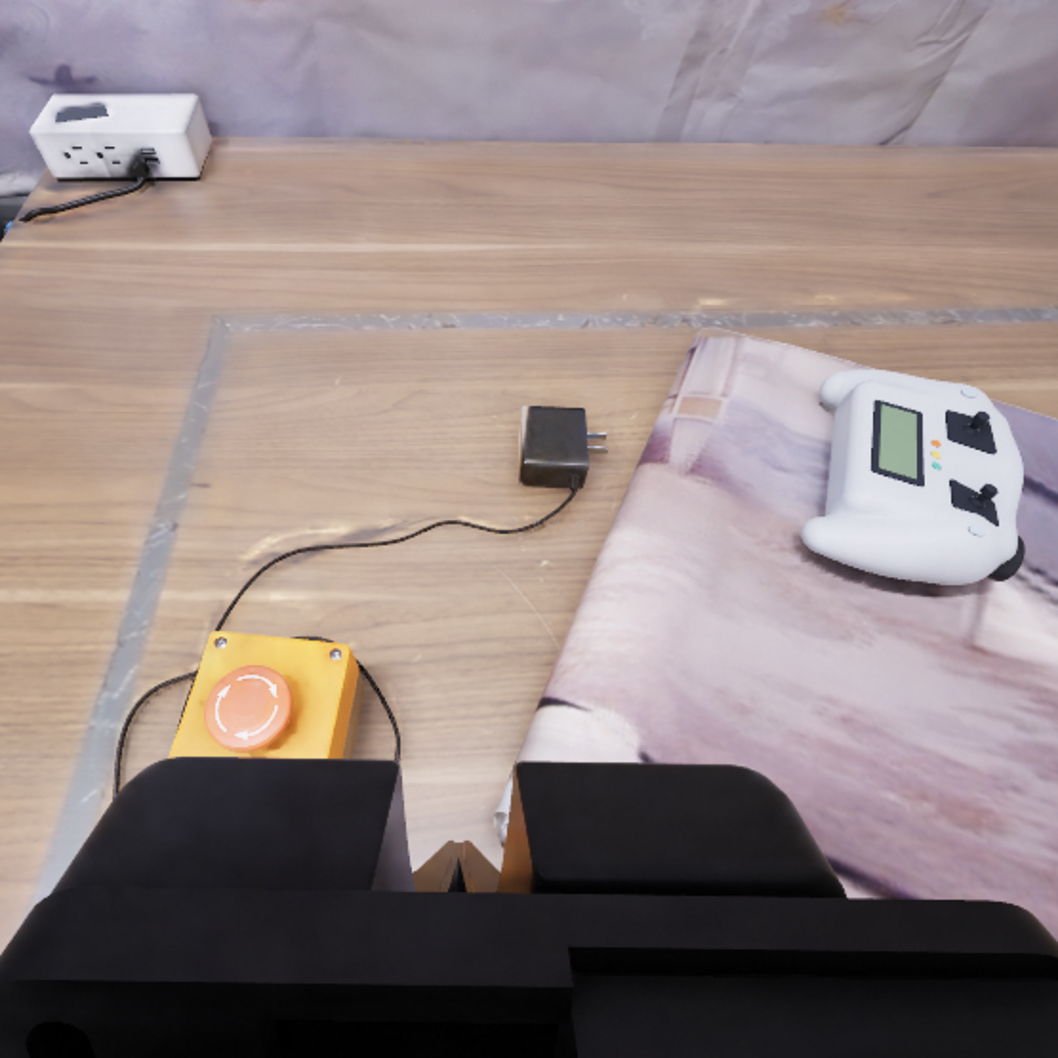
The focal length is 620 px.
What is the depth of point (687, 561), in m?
0.361
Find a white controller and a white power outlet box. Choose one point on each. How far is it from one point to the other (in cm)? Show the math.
White controller: pixel (935, 492), depth ≈ 33.7 cm
White power outlet box: pixel (67, 147), depth ≈ 57.7 cm
Gap across the image ≈ 70.8 cm
Depth gap = 57.7 - 33.7 = 24.0 cm
Total distance = √(gap across the image² + depth gap²) = √(70.8² + 24.0²) = 74.8 cm
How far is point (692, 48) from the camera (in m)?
0.579
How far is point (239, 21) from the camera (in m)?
0.569
